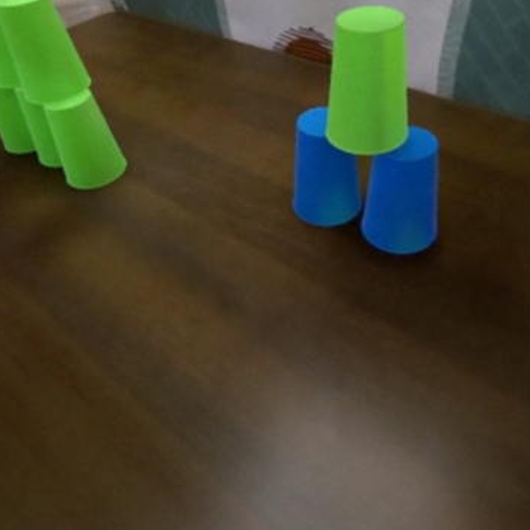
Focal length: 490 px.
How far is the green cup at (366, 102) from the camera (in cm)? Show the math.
Physical size ≈ 9.6 cm
Edge pixels: (366, 6), (366, 155)
Size in the image = 155 − 6 = 149 px
Distance from the camera = focal length × physical size / size in the image = 490 × 9.6 / 149 = 31.6 cm
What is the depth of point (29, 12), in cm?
39.1
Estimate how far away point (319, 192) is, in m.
0.39
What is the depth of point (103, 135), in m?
0.46
